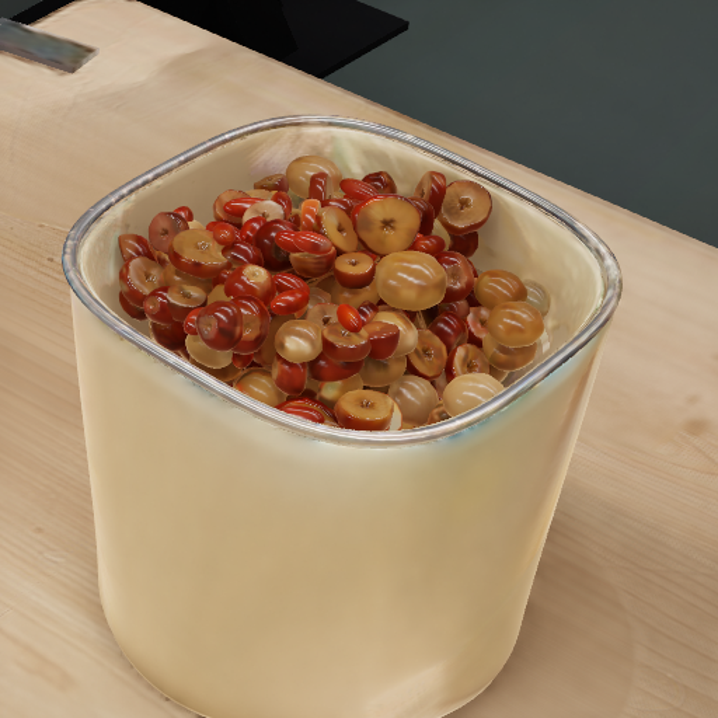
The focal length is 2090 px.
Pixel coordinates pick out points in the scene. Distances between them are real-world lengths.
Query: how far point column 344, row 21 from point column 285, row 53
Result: It's about 10 centimeters.
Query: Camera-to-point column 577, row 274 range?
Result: Somewhere near 63 centimeters.
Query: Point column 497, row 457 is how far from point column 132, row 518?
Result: That's roughly 11 centimeters.
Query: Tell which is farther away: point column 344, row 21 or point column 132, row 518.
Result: Point column 344, row 21 lies farther out.
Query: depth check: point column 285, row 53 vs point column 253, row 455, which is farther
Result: Point column 285, row 53.
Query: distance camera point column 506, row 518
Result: Its depth is about 60 centimeters.
